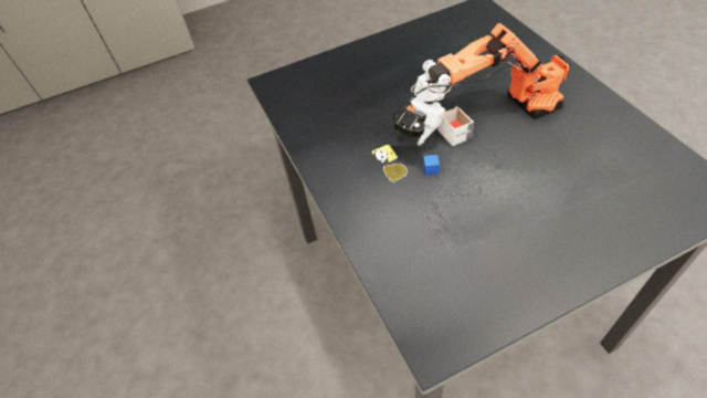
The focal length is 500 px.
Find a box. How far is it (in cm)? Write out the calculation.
Pixel: (445, 129)
Edge pixels: (444, 138), (467, 115)
Apparent size = √((467 - 444)² + (138 - 115)²) = 33 px
Actual size ≈ 6.9 cm
Depth = focal length × actual size / apparent size = 500 × 6.9 / 33 = 104.5 cm
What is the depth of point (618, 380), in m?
1.462
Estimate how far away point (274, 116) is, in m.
1.217
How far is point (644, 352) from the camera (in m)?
1.507
